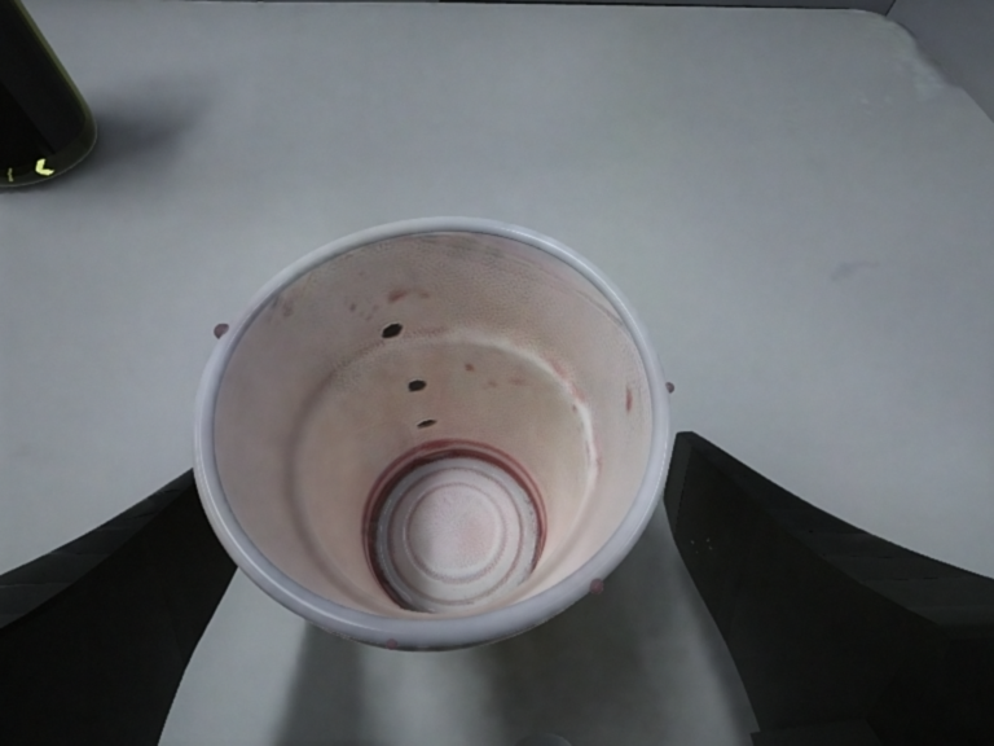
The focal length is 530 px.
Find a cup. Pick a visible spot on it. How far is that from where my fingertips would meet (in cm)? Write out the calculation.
Where the fingertips would meet: pixel (462, 474), depth: about 12.5 cm
Cup: pixel (461, 417), depth: about 14.7 cm
Ahead = object depth - fingertip depth = 14.7 - 12.5 = 2.2 cm
Right of the fingertips: about -0.2 cm
Down from the fingertips: about -1.1 cm
Total distance = sqrt(ahead^2 + right^2 + down^2) = sqrt(2.2^2 + (-0.2)^2 + (-1.1)^2) = 2.5 cm
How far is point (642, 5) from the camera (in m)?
0.339
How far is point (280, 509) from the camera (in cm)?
9.3
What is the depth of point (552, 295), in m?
0.105
